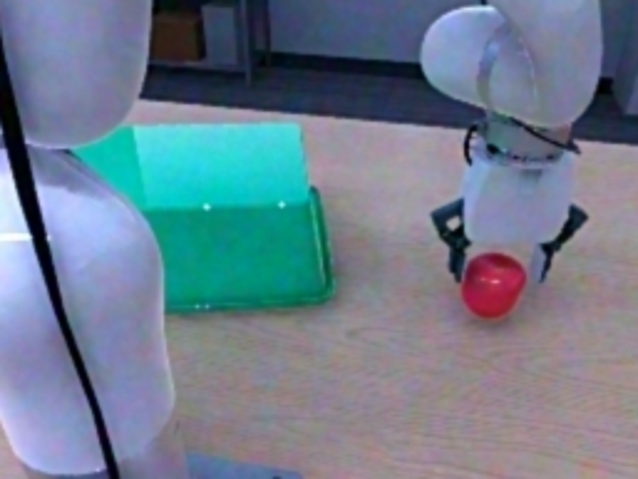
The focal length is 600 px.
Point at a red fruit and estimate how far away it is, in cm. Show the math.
Position in the image: (487, 289)
Edge pixels: (481, 317), (502, 253)
Apparent span = sqrt((502 - 481)^2 + (317 - 253)^2) = 67 px
Real span ≈ 7.8 cm
Depth = focal length * real span / apparent span = 600 * 7.8 / 67 = 69.9 cm
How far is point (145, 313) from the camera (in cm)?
30.5
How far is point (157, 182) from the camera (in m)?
0.696
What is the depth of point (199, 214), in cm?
65.6
